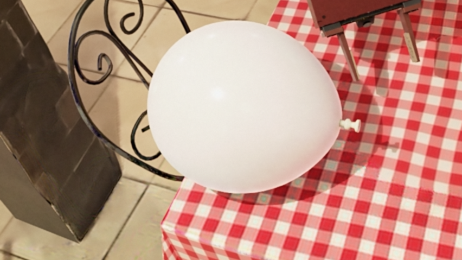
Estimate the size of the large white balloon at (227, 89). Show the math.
Actual size ≈ 21.3 cm
Edge pixels: (186, 34), (294, 179)
Size in the image = √((294 − 186)² + (179 − 34)²) = 181 px
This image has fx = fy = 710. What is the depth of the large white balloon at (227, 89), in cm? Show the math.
Depth = focal length × actual size ÷ size in the image = 710 × 21.3 ÷ 181 = 83.6 cm
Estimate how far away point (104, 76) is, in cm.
121.3
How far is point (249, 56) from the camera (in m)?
0.805
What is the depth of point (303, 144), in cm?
80.7
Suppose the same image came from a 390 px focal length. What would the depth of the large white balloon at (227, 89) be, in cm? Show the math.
Depth = focal length × actual size ÷ size in the image = 390 × 21.3 ÷ 181 = 45.9 cm
